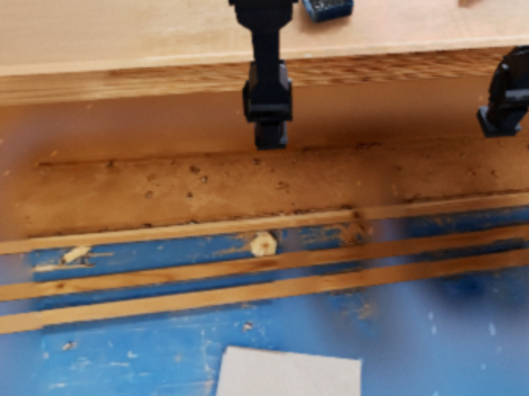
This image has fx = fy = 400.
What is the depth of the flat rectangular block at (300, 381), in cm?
86.5
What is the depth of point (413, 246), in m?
1.005
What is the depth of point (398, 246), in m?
1.007
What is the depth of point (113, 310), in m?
0.962
